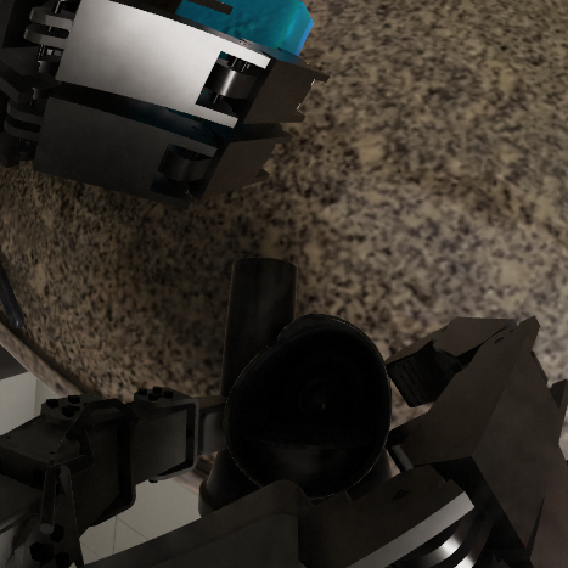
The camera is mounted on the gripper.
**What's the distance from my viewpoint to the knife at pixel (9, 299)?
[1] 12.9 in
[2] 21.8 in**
1

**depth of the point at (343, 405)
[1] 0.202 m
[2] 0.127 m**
1

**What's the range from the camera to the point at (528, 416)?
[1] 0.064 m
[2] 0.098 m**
1

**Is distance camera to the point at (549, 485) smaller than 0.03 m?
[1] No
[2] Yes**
1

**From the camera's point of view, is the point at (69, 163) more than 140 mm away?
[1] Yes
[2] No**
2

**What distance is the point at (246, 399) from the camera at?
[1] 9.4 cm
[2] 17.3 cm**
2

